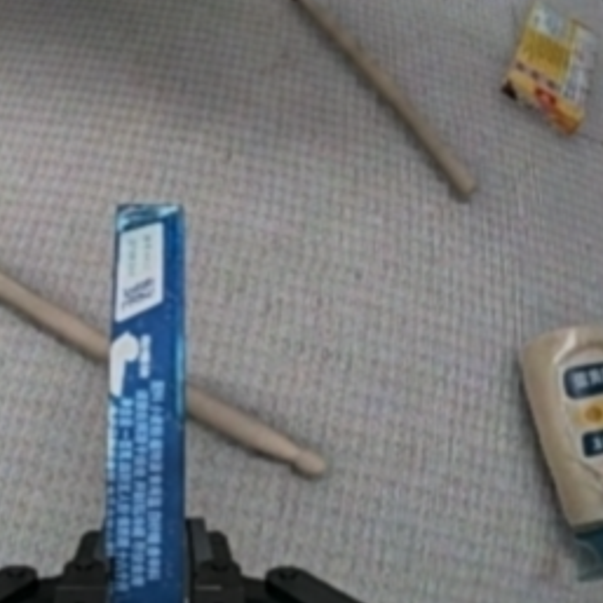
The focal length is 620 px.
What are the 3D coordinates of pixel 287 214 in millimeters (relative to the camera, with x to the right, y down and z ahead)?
(-8, -55, 397)

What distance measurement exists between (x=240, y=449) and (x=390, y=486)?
89 mm

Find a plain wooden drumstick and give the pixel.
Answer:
(90, 339)

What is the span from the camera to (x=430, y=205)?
422mm

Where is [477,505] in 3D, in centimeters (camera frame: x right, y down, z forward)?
(10.8, 11.6, 34.6)

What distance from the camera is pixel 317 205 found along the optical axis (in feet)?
1.33

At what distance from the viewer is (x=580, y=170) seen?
0.47m

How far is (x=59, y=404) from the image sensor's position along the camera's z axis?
0.32 m

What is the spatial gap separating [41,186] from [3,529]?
0.22 metres

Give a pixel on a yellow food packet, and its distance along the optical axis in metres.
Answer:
(557,55), 0.494 metres

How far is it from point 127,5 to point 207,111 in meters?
0.13

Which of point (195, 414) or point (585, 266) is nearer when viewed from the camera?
point (195, 414)

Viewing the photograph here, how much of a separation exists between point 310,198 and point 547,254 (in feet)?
0.58

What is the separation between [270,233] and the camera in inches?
15.31

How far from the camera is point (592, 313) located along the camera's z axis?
1.369ft

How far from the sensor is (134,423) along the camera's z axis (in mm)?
177

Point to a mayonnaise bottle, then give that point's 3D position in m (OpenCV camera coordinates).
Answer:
(597, 454), at (0.175, 0.082, 0.327)

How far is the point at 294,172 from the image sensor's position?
1.349ft
